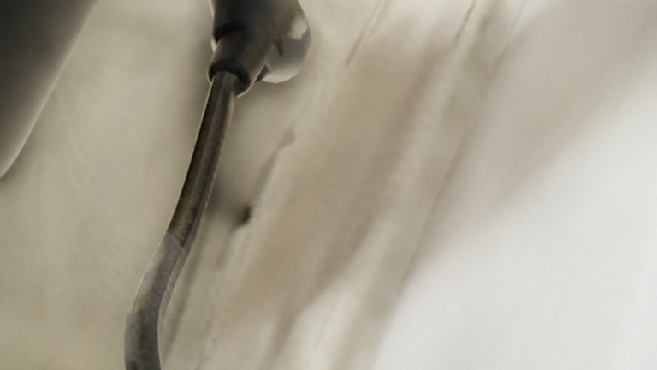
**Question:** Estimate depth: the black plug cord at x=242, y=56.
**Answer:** Its depth is about 323 millimetres.

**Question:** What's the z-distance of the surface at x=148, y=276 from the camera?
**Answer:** 270 millimetres, roughly.

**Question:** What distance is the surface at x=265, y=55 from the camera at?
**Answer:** Somewhere near 335 millimetres.

